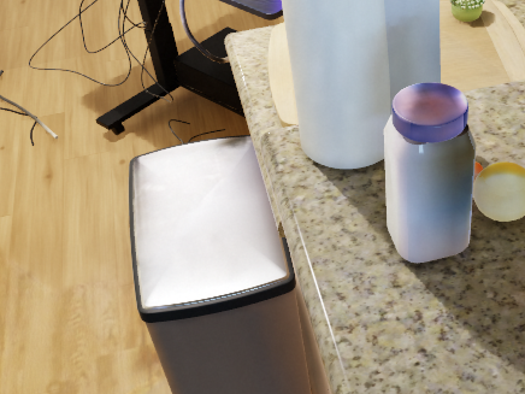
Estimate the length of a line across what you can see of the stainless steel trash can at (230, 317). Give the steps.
Physical size ≈ 24.5 cm
Edge pixels: (150, 335), (297, 303)
Size in pixels = sqrt((297 - 150)^2 + (335 - 303)^2) = 150 px
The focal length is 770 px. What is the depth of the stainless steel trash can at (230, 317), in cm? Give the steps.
Distance from the camera = focal length * physical size / size in pixels = 770 * 24.5 / 150 = 125.8 cm
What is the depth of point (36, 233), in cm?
230.0
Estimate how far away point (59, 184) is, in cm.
245.9
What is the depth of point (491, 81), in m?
1.18
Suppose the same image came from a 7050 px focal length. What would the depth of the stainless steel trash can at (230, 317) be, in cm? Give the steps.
Distance from the camera = focal length * physical size / size in pixels = 7050 * 24.5 / 150 = 1151.5 cm
